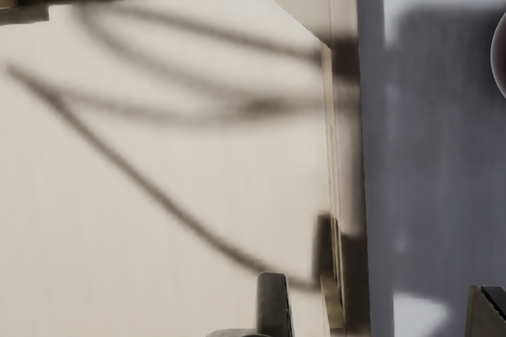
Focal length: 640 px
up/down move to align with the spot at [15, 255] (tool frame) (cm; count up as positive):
-2.6
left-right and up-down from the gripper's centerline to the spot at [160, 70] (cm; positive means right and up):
-6.8, 5.3
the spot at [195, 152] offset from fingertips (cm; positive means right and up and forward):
-5.4, 2.0, 9.9
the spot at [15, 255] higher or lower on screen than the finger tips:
higher
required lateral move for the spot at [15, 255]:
left
